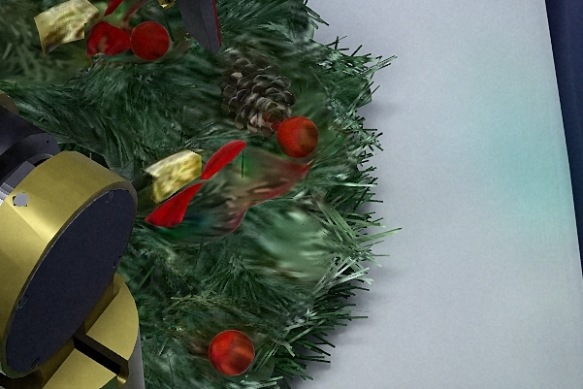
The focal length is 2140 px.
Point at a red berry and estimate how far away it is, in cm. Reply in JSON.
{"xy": [147, 38], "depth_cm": 119.2}
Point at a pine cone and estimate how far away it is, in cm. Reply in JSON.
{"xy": [248, 98], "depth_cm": 117.3}
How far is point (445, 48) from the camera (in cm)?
130.1
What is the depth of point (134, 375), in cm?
63.6
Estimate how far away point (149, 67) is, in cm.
118.9
